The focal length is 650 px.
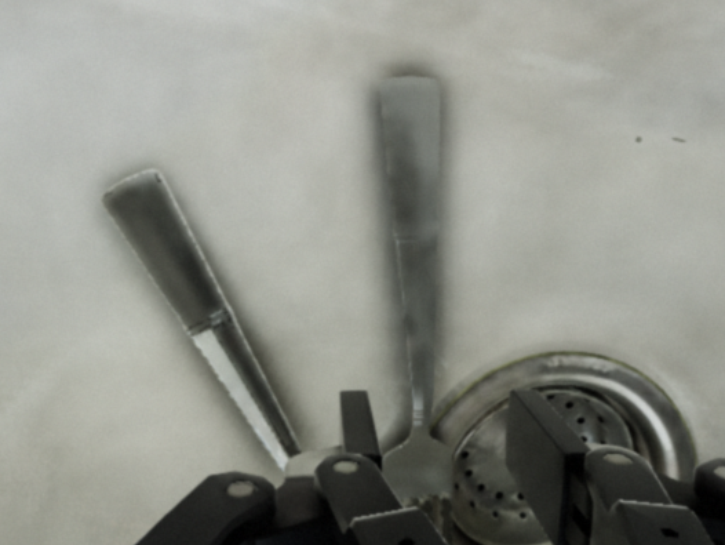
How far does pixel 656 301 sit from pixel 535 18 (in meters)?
0.110

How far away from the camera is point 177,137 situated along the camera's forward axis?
8.28 inches

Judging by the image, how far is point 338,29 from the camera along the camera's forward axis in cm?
20.7

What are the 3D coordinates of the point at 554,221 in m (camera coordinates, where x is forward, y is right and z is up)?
(0.229, 0.068, 0.018)

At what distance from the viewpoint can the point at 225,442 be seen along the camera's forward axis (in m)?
0.228

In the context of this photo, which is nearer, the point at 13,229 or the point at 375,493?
the point at 375,493

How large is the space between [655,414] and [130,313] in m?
0.194

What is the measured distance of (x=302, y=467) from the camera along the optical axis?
12.8 cm

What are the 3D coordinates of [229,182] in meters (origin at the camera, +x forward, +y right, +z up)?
(0.214, -0.043, 0.029)

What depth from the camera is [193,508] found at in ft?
0.339

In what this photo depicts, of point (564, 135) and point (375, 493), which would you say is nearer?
point (375, 493)

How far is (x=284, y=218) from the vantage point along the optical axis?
217 mm

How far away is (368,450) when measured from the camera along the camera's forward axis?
128mm

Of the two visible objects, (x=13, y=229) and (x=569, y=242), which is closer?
(x=13, y=229)

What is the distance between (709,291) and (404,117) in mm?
131

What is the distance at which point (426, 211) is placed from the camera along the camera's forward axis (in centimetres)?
21.4

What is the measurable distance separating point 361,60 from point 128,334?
118 millimetres
